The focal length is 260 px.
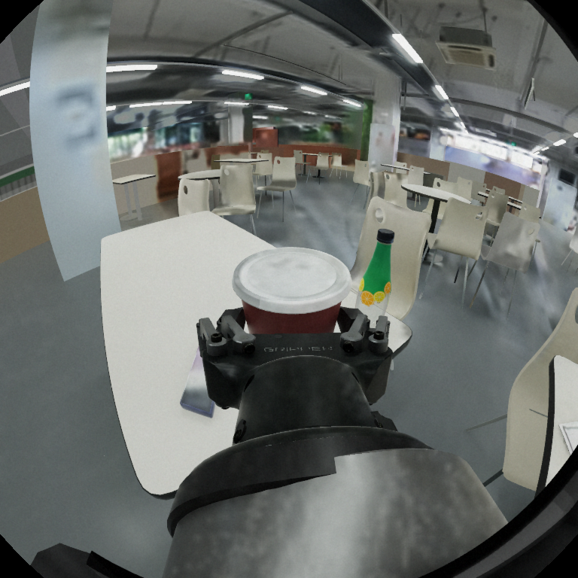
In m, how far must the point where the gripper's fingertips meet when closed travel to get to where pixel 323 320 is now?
0.060

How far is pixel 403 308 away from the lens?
3.654ft

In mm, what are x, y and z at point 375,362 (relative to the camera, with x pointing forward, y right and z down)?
(110, 39, 33)

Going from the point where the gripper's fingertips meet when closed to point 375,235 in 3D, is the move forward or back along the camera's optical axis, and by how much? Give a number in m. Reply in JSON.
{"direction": "forward", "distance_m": 0.963}

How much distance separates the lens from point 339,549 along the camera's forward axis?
1.9cm

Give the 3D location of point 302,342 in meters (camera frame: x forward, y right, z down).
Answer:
(0.132, 0.007, 0.027)

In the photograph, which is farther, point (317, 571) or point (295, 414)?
point (295, 414)

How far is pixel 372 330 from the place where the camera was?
164 millimetres

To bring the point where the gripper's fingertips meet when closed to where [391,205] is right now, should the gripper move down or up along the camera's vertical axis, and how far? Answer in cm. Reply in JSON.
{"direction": "up", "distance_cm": 39.7}

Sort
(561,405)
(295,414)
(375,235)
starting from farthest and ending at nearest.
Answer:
(375,235) → (561,405) → (295,414)

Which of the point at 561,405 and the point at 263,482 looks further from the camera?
the point at 561,405

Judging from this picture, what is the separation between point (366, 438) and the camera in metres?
0.038

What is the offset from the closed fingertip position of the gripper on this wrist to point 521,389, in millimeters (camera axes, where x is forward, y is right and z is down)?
(430, 886, 368)

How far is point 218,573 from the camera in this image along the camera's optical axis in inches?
0.69

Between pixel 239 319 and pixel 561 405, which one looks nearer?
pixel 239 319

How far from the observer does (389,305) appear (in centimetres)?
115.4

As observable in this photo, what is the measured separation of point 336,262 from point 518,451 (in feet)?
2.884

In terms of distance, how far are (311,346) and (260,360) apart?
0.028 m

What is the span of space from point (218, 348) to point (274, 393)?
0.162 ft

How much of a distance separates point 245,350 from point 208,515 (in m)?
0.086

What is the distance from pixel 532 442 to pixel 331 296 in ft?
3.151

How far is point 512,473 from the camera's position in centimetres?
41.3

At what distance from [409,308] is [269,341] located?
111.1 centimetres

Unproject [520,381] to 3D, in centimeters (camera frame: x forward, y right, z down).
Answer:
(67.5, 88.5, 35.3)

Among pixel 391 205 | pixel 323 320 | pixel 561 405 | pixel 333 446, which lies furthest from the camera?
pixel 391 205

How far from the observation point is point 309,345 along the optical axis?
127 millimetres

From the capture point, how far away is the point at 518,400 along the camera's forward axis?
2.089ft
